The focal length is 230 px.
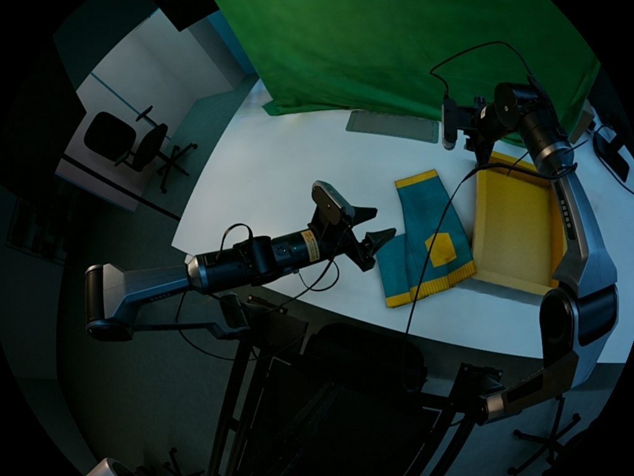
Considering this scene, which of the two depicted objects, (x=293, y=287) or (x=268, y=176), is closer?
(x=293, y=287)

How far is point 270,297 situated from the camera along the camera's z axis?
139.3cm

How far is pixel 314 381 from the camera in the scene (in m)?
0.527

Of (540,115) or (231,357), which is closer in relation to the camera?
(540,115)

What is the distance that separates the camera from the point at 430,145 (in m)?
0.585

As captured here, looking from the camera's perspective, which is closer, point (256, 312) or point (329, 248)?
point (329, 248)

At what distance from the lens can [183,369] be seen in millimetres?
1421

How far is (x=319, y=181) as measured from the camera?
0.333 meters

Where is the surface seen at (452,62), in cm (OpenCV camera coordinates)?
(35.0, -45.4, 39.7)

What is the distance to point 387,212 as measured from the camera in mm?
569

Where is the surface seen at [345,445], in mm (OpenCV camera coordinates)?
(78, 566, 441)

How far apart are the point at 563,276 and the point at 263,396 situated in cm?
71.6

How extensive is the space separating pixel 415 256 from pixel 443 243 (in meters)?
0.077

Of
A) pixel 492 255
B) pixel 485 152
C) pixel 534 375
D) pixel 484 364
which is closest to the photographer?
pixel 534 375

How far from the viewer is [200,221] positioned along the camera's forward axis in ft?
2.478

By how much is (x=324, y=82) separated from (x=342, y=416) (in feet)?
3.246

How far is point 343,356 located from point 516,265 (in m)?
0.837

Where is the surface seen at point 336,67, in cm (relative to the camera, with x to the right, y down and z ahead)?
(5.9, -51.4, 56.1)

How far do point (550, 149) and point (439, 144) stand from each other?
49.8cm

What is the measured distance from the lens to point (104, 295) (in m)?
0.197

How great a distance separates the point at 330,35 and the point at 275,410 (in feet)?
3.469

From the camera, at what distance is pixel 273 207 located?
2.208ft

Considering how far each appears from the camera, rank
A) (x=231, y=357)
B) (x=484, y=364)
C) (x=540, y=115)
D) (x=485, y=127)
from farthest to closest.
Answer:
(x=231, y=357) → (x=484, y=364) → (x=485, y=127) → (x=540, y=115)
